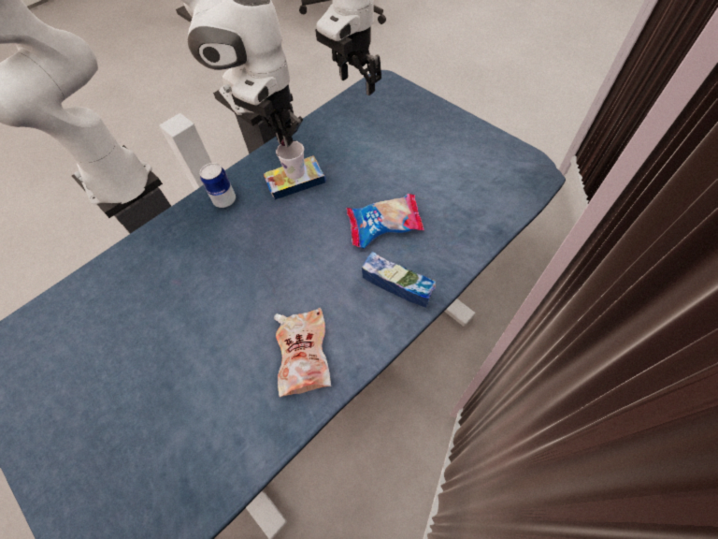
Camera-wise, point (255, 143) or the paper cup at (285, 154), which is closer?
the paper cup at (285, 154)
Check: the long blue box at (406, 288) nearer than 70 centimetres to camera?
nope
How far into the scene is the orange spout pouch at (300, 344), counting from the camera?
~89.4 centimetres
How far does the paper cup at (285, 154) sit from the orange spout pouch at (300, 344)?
~53.3 centimetres
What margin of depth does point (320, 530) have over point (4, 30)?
~59.0 centimetres
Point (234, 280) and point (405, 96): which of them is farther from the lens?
point (405, 96)
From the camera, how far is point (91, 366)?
~91.2 centimetres
